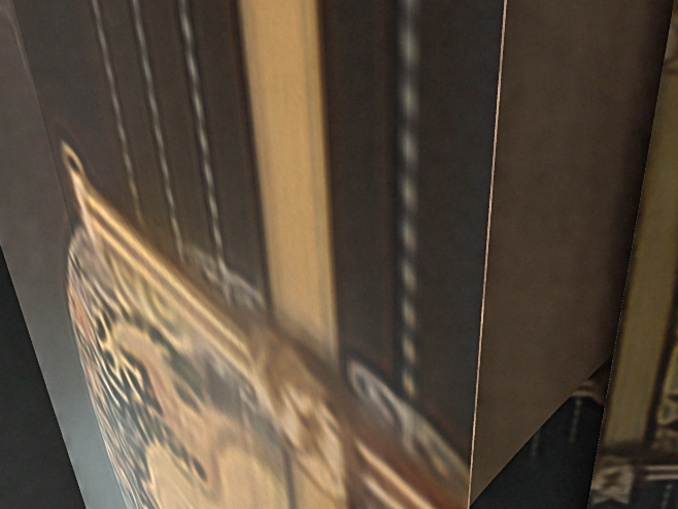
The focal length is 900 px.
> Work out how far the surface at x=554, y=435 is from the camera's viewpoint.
Looks like 9.0 in.
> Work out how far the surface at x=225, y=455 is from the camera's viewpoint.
Looks like 4.2 in.
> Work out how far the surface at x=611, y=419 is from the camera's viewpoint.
Looks like 8.2 in.
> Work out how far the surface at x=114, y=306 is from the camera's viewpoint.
Looks like 4.8 in.
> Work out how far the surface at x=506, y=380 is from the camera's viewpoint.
Looks like 8.7 in.
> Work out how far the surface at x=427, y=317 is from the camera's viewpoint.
Looks like 2.3 in.
